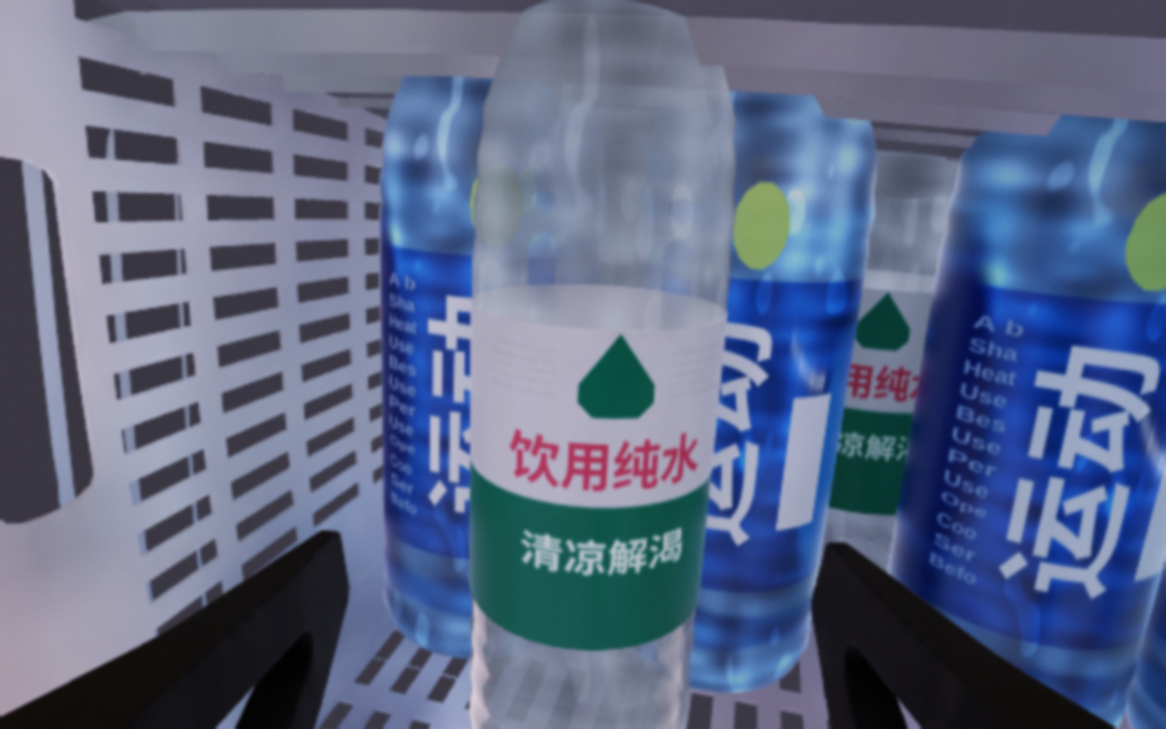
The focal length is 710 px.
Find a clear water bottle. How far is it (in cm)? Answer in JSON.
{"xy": [583, 154], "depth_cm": 13.9}
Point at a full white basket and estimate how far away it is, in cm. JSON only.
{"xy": [77, 622], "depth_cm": 18.2}
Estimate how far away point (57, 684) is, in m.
0.179
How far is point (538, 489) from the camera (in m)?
0.158
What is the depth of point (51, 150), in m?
0.159
